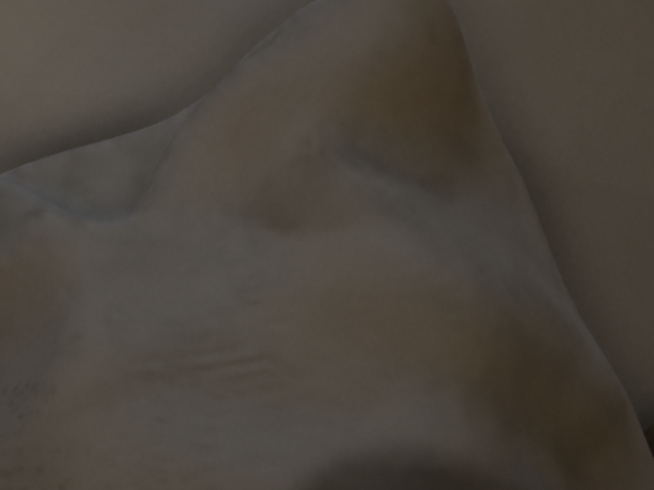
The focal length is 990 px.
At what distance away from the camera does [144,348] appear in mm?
109

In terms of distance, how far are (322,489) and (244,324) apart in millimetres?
21

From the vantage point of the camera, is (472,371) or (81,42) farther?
(81,42)

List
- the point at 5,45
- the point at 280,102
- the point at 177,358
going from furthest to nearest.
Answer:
the point at 5,45 → the point at 280,102 → the point at 177,358

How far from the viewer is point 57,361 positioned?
108 mm

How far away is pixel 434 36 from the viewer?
137mm

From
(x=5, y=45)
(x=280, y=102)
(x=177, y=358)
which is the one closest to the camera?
(x=177, y=358)

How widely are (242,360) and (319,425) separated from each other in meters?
0.011

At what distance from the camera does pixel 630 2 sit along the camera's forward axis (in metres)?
0.191

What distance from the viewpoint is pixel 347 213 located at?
0.121 metres

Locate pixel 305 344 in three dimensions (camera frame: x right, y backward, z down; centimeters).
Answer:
(-0.3, -11.4, 1.1)

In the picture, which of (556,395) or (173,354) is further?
(556,395)

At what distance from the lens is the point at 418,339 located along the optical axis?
11.7cm

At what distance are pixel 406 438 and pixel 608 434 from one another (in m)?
0.048

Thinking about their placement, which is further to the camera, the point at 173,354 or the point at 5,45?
the point at 5,45

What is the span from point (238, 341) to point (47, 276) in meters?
0.024

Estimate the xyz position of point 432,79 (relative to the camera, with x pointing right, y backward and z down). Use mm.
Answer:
(14, -138, -23)

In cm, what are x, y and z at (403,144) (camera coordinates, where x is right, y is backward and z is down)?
(1.0, -13.5, -1.3)

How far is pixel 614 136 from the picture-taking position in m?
0.188

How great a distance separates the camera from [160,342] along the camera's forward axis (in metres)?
0.110

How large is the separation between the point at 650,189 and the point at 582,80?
0.077ft

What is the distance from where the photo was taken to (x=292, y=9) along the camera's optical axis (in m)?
0.180

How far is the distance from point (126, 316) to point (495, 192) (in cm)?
6.4
